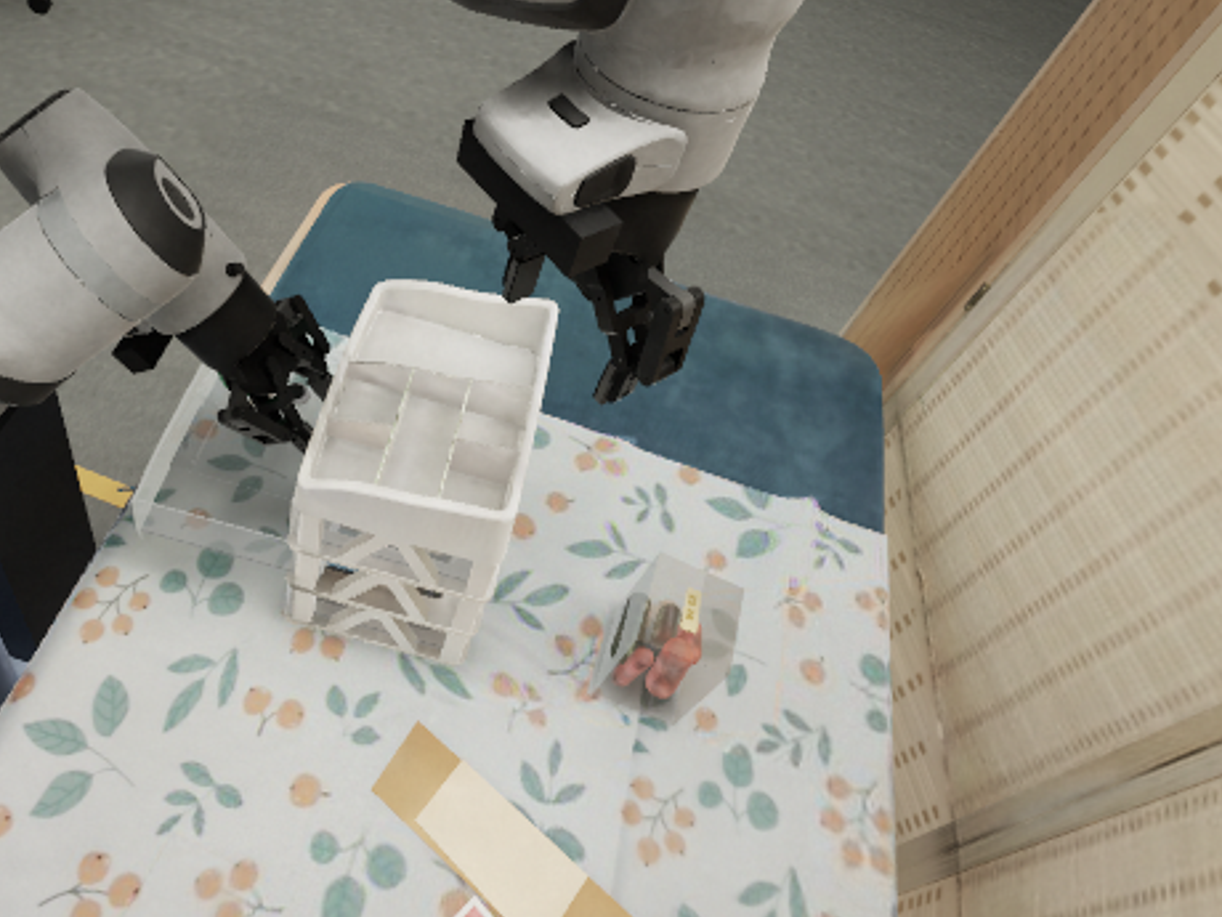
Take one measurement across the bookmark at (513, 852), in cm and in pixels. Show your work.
Real span: about 6.4 cm
Edge pixels: (477, 892), (536, 828)
Apparent span = sqrt((536 - 477)^2 + (892 - 828)^2) = 87 px
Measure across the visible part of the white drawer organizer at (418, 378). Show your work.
Real span: about 29.6 cm
Edge pixels: (292, 621), (386, 282)
Apparent span = sqrt((386 - 292)^2 + (621 - 282)^2) = 352 px
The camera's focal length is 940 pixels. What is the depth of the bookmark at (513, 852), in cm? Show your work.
Distance = focal length * real span / apparent span = 940 * 6.4 / 87 = 69.1 cm
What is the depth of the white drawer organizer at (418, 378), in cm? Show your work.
Distance = focal length * real span / apparent span = 940 * 29.6 / 352 = 79.0 cm
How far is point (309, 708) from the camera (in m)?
0.766
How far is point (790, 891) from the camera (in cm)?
74.2
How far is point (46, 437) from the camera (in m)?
0.976
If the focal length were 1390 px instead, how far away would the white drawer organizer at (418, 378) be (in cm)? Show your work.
Distance = focal length * real span / apparent span = 1390 * 29.6 / 352 = 116.9 cm
